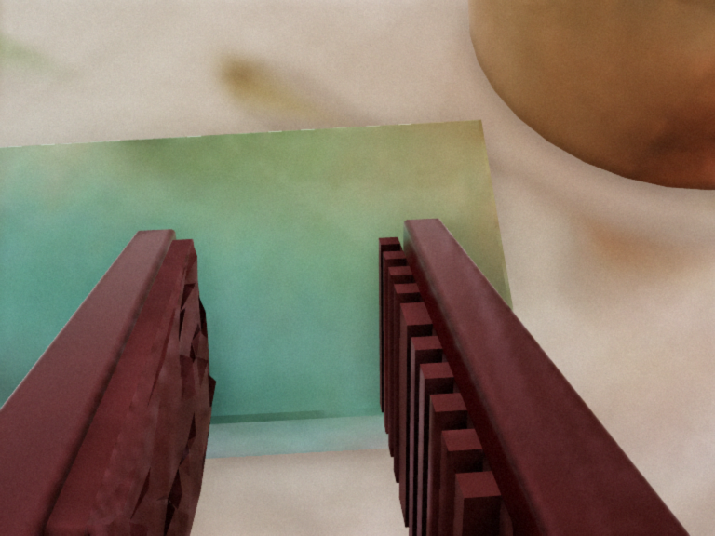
closest between pixel (639, 53) and pixel (170, 419)	Pixel (170, 419)
depth to pixel (240, 197)	0.107 metres
farther from lens, pixel (328, 393) or pixel (617, 480)	Pixel (328, 393)
